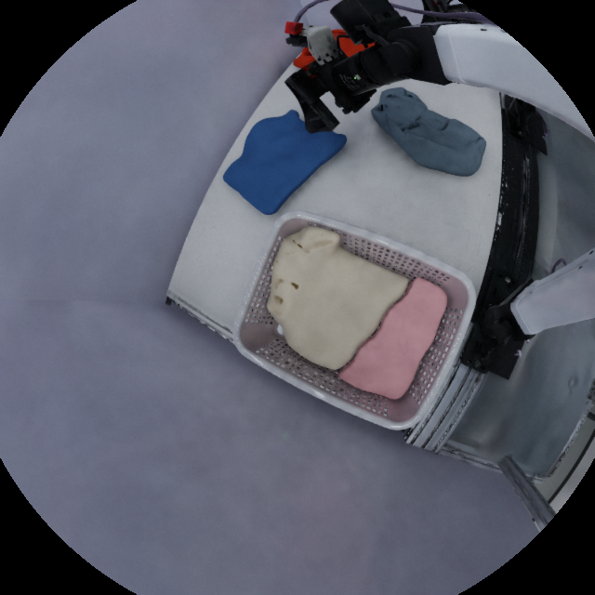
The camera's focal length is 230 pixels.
**Question:** Guess how far the blue cloth @ (270,168) is from the lens. Give it in inches. No need to be exact.
**Answer:** 19 in.

**Question:** How far does the pink cloth @ (372,364) lie from the point of view of this shot? Give it in inches. No need to be exact.
**Answer:** 15 in.

**Question:** Could you figure out which of the basket @ (242,332) and the surface at (369,513) is farther away?
**Answer:** The basket @ (242,332).

